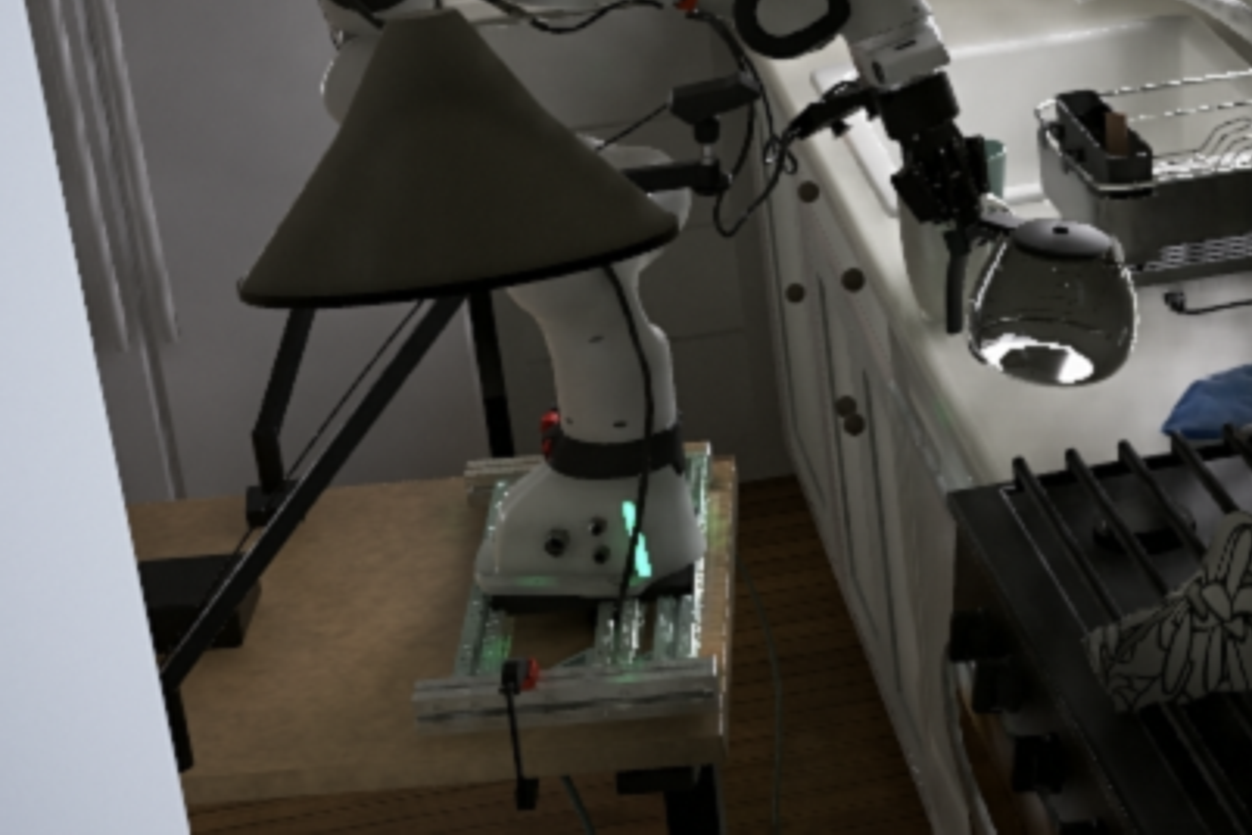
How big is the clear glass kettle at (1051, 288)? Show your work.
Actual span ≈ 16.3 cm
Edges: (1051, 218), (1051, 385)
Apparent span = 385 - 218 = 167 px
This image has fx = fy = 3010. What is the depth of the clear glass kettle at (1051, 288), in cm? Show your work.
Distance = focal length · actual span / apparent span = 3010 · 16.3 / 167 = 293.8 cm
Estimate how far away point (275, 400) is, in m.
3.19
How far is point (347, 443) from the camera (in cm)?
256.4
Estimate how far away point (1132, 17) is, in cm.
418.4
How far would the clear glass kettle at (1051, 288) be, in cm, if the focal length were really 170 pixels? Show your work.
Distance = focal length · actual span / apparent span = 170 · 16.3 / 167 = 16.6 cm
